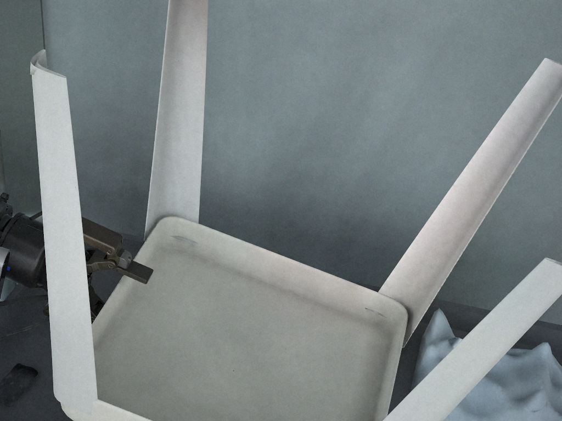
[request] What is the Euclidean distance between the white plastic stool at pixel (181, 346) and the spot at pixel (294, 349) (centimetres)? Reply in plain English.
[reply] Roughly 14.1 centimetres in a straight line.
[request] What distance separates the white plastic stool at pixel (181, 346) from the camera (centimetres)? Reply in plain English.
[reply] Looks like 113.9 centimetres.
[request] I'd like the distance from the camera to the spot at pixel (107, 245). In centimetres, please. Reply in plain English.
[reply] The spot at pixel (107, 245) sits about 108.1 centimetres away.
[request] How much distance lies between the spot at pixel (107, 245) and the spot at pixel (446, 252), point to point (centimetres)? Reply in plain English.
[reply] That's roughly 40.6 centimetres.
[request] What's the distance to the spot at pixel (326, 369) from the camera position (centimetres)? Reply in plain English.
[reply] 117.4 centimetres from the camera.
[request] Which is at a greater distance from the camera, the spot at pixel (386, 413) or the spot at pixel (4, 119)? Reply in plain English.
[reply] The spot at pixel (4, 119) lies farther out.
